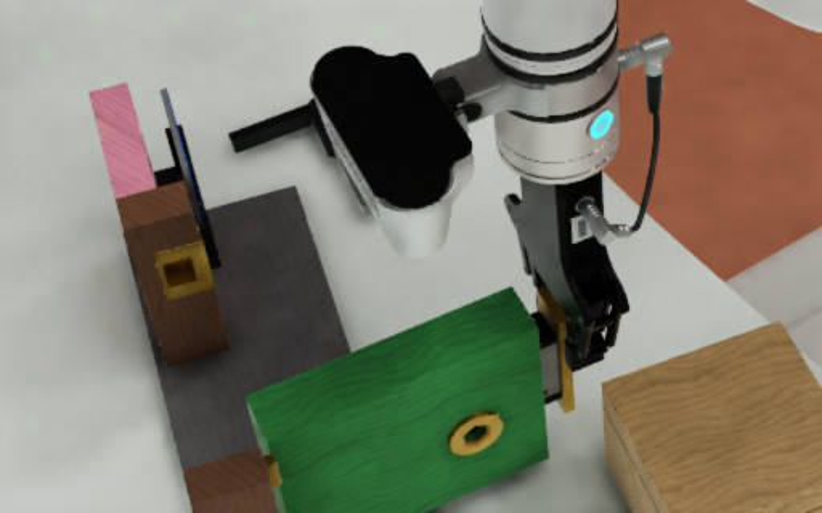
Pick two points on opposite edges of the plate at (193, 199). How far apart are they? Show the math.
Actual size ~ 7.9 cm
Opposite edges: (163, 88), (200, 224)
Size in pixels = sqrt((200 - 163)**2 + (224 - 88)**2) = 141 px
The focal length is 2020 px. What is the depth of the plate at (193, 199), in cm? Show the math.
Distance = focal length * actual size / size in pixels = 2020 * 7.9 / 141 = 113.2 cm
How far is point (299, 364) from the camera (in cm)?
114.1
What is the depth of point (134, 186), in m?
1.07
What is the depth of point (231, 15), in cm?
134.4
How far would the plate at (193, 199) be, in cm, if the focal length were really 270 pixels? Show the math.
Distance = focal length * actual size / size in pixels = 270 * 7.9 / 141 = 15.1 cm
